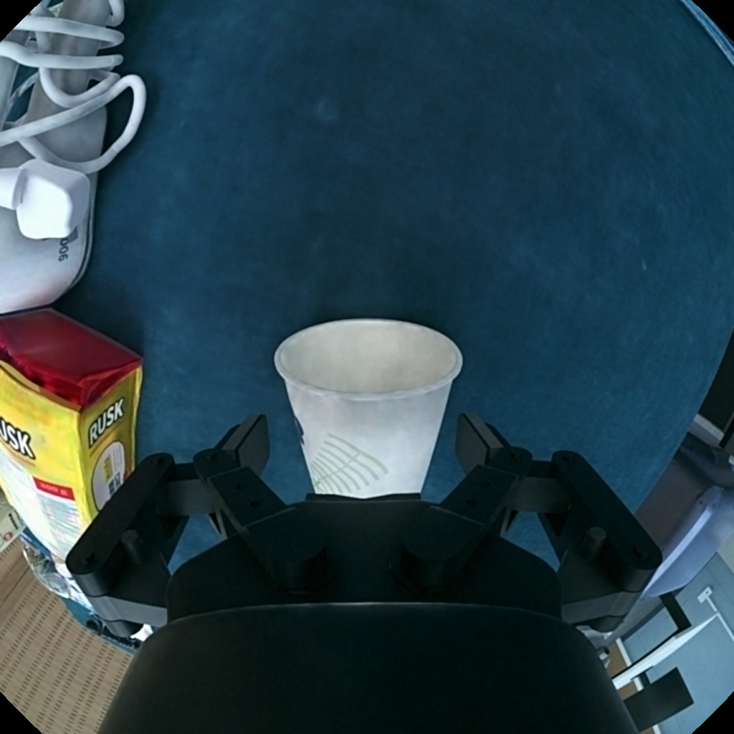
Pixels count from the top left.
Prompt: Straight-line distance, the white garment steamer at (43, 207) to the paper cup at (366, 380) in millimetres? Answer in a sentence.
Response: That's roughly 177 mm.

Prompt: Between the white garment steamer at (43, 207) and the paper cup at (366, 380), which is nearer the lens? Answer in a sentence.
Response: The white garment steamer is the nearer one.

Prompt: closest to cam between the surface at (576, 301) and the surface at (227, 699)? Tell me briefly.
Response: Should be the surface at (227, 699).

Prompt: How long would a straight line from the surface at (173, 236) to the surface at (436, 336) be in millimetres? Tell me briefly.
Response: Around 143 mm.

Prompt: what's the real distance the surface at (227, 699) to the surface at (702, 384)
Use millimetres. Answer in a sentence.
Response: That's roughly 336 mm.

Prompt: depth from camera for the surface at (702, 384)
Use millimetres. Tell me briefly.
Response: Roughly 183 mm.

